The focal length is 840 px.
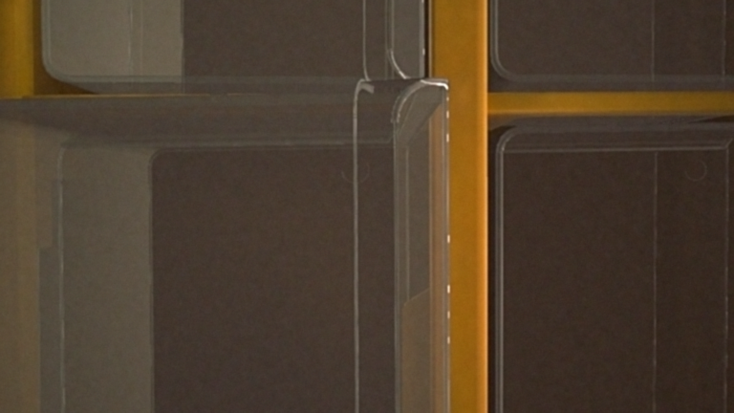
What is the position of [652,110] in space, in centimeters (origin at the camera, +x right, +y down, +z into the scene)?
(5.7, -1.9, 17.0)

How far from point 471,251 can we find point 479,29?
4.4 centimetres

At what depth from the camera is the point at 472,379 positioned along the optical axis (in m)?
0.17

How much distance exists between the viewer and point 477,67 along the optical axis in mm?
166

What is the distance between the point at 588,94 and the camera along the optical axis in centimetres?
17.0

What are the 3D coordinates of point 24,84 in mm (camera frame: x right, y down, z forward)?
(-70, -25, 172)

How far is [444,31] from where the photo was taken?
6.55 inches

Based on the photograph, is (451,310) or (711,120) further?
(711,120)

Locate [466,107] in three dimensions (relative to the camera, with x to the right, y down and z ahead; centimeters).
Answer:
(2.0, -2.0, 16.7)

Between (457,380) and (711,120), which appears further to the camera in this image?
(711,120)

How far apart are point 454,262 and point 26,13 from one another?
0.10 m

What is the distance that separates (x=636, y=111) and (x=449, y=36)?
4.1 centimetres

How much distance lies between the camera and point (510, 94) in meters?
0.17

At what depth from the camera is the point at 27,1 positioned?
0.569ft

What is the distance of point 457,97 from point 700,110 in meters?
0.05

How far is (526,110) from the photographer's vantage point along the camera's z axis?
0.557ft

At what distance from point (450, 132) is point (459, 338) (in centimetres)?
4.1

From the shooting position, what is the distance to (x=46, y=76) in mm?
184

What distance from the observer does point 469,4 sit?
0.17m

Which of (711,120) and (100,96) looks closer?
(100,96)

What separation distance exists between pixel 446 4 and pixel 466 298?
5.8 centimetres
